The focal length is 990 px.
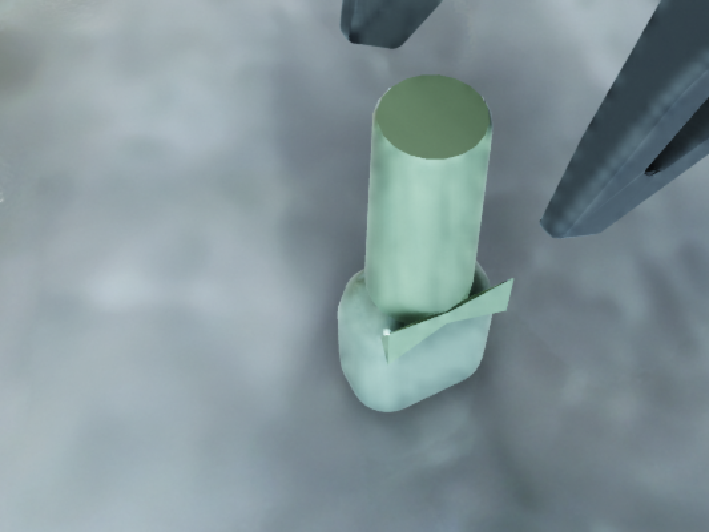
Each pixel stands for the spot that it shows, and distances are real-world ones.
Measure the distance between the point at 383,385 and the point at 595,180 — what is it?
0.08 meters

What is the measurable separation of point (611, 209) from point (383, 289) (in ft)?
0.16

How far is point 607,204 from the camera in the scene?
0.462ft

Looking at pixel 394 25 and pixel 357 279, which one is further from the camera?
pixel 357 279

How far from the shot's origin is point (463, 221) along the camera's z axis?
0.16 meters

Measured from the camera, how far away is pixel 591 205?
13.7 centimetres

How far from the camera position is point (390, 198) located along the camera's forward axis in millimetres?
158

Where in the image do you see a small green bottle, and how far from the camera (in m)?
[394, 363], 0.192 m

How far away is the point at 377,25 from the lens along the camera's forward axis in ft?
0.55

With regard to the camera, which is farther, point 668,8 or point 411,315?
point 411,315

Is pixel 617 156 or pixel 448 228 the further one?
pixel 448 228

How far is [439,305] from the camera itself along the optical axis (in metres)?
0.18

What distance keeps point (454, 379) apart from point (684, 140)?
8.6 cm

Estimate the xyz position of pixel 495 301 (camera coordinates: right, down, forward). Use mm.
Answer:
(27, 7, 187)

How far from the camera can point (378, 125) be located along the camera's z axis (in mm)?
151

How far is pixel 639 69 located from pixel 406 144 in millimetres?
39

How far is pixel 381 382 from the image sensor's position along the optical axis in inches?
7.81

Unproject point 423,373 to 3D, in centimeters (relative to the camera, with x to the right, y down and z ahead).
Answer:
(1.4, 2.2, 20.1)
